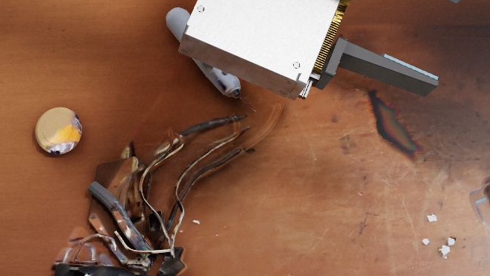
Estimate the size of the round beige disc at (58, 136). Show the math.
True span ≈ 4.1 cm
Endpoints: (58, 107), (58, 154)
Span in the image = 154 - 107 = 47 px
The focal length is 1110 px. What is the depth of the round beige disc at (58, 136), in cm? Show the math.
Distance from the camera = focal length · true span / span in the image = 1110 · 4.1 / 47 = 96.8 cm
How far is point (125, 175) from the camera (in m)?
0.931
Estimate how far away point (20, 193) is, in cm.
94.2
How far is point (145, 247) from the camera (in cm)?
89.6
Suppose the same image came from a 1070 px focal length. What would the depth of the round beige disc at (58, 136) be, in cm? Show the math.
Distance from the camera = focal length · true span / span in the image = 1070 · 4.1 / 47 = 93.3 cm
